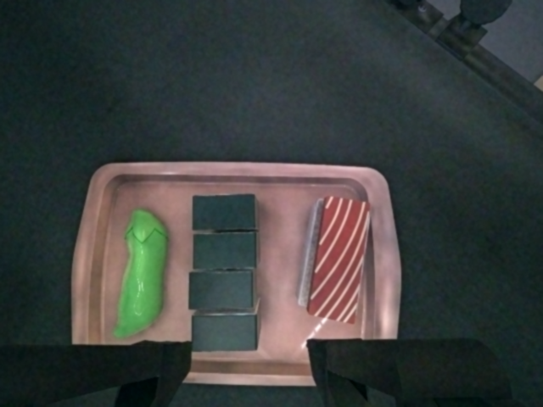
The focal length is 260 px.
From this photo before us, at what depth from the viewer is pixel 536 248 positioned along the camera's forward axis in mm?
187

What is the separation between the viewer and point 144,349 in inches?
3.19

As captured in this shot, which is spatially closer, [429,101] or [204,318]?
[204,318]

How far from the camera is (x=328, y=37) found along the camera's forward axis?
20.9 cm

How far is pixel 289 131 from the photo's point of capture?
0.201 metres

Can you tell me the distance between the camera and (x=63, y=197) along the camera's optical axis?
197mm

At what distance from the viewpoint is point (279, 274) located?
0.609 feet

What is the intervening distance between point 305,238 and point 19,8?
0.307 m

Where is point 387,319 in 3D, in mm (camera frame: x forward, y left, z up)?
(172, -78, -78)

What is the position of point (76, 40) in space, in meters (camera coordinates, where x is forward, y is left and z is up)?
(0.213, 0.162, 0.135)

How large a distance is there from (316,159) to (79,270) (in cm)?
18.9

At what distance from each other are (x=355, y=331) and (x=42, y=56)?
328 mm

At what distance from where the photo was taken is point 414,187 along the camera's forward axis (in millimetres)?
194

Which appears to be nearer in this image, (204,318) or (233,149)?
(204,318)

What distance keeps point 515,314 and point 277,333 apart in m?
0.169

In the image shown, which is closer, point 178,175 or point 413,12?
point 178,175

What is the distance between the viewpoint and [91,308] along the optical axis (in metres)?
0.178
